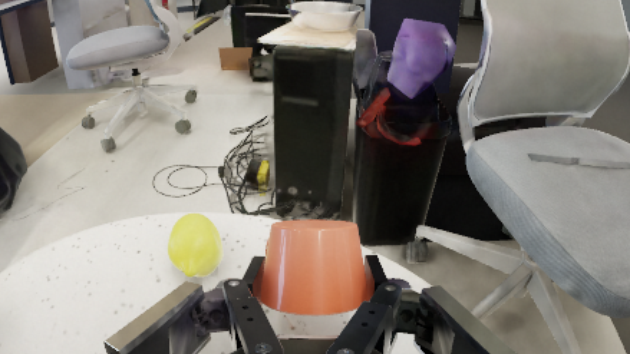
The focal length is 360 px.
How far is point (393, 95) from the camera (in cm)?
81.7
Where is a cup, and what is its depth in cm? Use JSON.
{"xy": [310, 260], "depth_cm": 15.9}
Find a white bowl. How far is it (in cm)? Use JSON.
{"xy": [327, 20], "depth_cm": 93.3}
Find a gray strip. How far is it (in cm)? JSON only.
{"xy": [566, 161], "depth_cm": 57.4}
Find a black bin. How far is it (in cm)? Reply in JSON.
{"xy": [408, 125], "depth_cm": 79.4}
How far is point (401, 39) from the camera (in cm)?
77.9
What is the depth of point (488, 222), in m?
1.082
